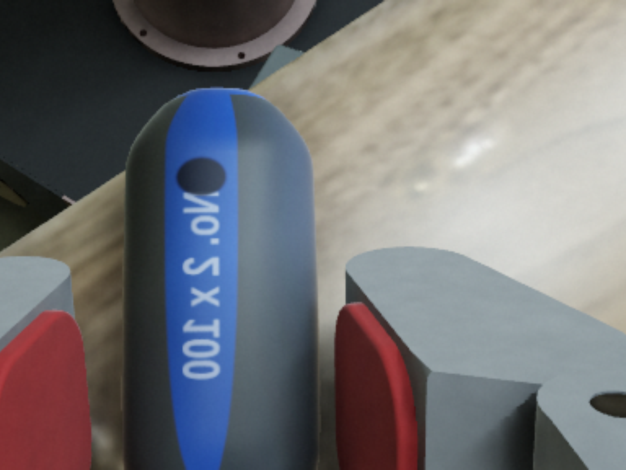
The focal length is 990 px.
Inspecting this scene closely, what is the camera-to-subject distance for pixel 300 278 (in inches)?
5.92

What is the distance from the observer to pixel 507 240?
18.2 cm

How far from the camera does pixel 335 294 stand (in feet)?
0.58

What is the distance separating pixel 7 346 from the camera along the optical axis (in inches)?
4.76

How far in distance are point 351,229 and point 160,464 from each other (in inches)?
2.38

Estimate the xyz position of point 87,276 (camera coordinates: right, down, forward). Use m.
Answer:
(-0.041, 0.008, 0.177)

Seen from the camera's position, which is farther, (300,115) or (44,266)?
(300,115)

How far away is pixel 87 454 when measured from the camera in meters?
0.14

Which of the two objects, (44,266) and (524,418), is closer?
(524,418)

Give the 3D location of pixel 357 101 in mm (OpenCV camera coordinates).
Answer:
(9, -25, 188)

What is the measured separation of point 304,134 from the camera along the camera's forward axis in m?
0.19

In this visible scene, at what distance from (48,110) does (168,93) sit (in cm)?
10.5

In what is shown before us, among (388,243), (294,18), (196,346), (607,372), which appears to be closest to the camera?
(607,372)

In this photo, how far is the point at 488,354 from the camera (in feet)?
0.37

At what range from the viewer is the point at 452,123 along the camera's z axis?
0.19m

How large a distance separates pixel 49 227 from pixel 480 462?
0.327ft

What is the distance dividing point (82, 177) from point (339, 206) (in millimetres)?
685
